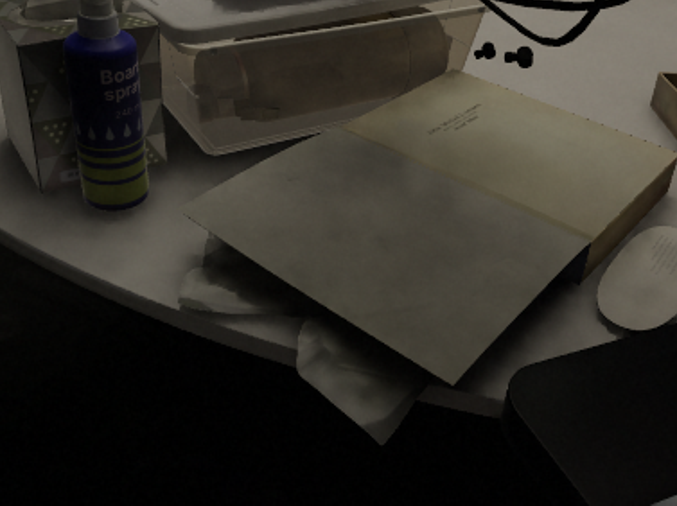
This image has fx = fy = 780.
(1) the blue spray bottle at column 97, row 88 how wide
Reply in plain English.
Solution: Roughly 50 millimetres.
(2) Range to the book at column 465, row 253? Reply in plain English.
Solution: Estimated at 537 millimetres.
